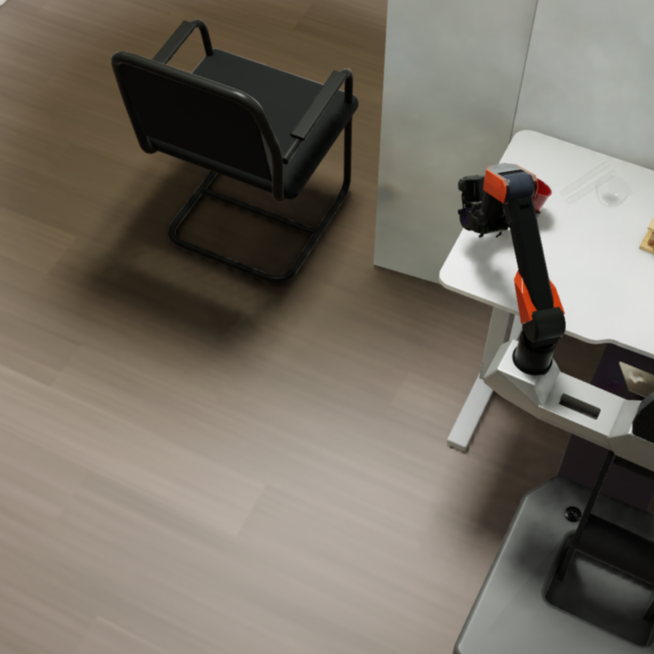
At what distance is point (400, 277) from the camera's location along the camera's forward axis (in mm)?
3809

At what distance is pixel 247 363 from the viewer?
11.811 ft

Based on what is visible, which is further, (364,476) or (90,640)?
(364,476)

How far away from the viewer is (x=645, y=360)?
2943mm

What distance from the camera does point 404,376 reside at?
357.9 cm

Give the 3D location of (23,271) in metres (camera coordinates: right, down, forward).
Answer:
(-0.985, -0.179, 3.801)

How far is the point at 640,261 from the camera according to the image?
9.445 ft

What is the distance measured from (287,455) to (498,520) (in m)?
0.623

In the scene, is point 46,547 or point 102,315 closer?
point 46,547

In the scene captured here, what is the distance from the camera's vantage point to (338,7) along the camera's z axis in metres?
4.612

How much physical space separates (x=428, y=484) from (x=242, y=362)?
685 mm

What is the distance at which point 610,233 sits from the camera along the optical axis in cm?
293.1

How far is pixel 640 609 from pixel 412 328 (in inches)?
44.80

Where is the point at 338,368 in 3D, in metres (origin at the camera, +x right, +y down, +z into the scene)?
(0.036, 0.127, 3.593)

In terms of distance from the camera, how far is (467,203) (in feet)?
9.190

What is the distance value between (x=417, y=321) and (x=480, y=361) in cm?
23.9
